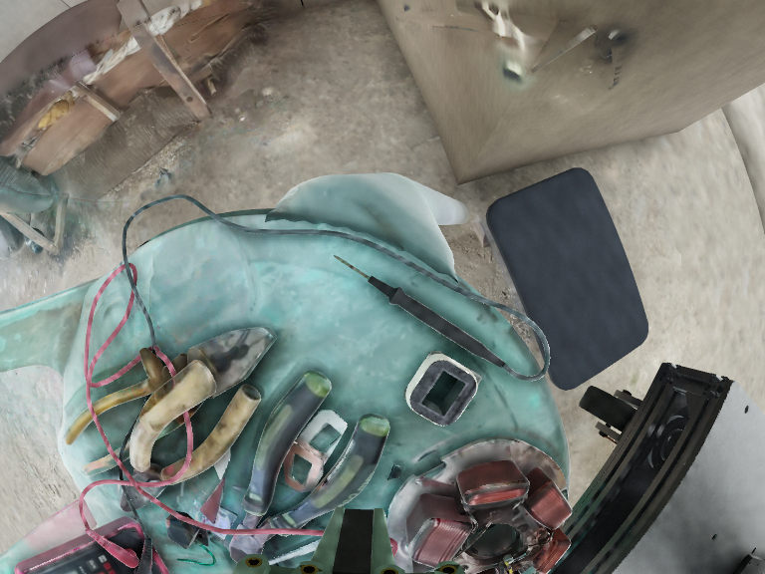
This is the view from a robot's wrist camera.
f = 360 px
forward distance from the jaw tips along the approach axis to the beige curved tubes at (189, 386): 2 cm
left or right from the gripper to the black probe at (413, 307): right
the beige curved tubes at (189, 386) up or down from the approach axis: up
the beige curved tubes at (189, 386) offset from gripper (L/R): left by 9 cm
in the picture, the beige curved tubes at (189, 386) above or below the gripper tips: above
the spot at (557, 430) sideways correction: right by 12 cm
